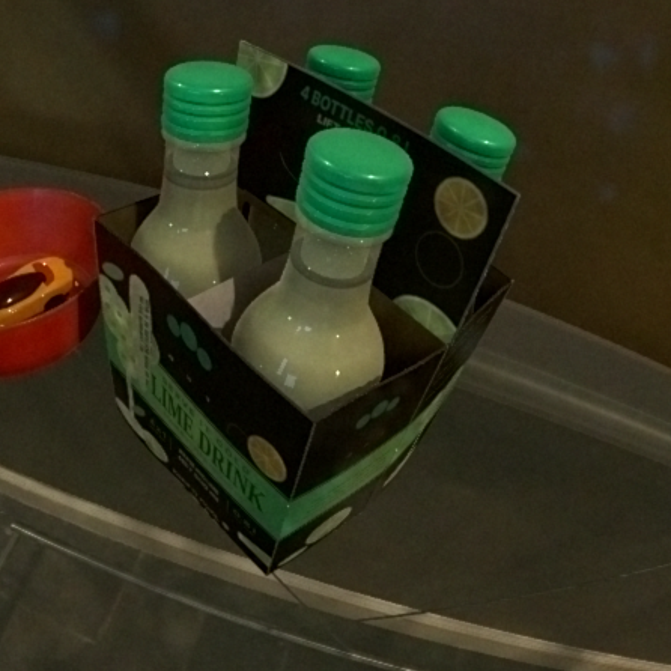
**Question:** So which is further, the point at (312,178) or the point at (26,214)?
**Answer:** The point at (26,214)

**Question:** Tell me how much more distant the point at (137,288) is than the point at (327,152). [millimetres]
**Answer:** Roughly 58mm

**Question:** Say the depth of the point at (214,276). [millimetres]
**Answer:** Roughly 178mm

